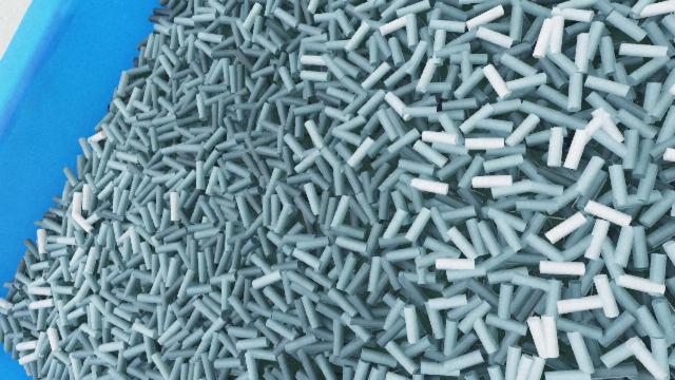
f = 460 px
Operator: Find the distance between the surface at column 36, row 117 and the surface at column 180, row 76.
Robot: 5.0 centimetres
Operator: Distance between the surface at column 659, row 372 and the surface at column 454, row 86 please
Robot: Looks like 7.5 centimetres.
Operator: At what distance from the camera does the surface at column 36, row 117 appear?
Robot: The surface at column 36, row 117 sits about 15.5 centimetres away.
